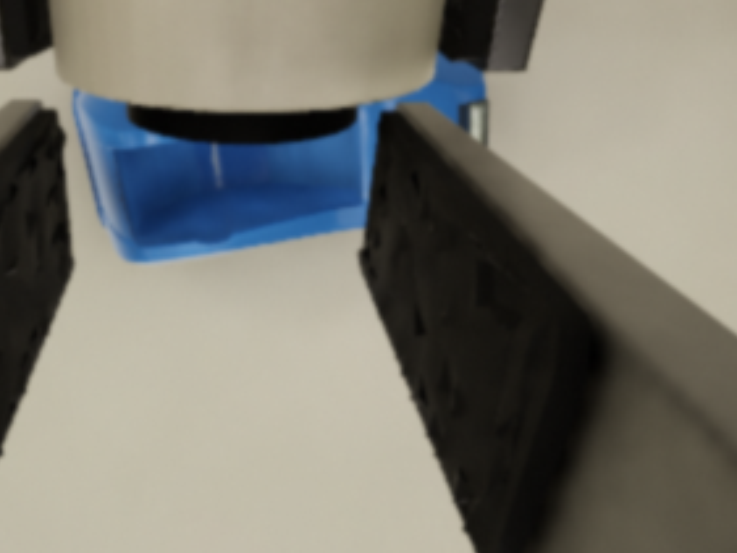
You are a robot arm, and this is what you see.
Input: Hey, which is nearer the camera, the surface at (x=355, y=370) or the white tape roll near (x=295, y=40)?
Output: the white tape roll near (x=295, y=40)
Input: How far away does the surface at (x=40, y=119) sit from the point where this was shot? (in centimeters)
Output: around 7.5 centimeters
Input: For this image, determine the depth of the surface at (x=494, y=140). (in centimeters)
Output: around 21.3 centimeters
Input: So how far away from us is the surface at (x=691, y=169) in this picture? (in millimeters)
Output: around 229 millimeters
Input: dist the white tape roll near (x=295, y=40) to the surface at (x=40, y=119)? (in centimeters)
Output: around 3.5 centimeters
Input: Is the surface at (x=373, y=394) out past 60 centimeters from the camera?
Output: no
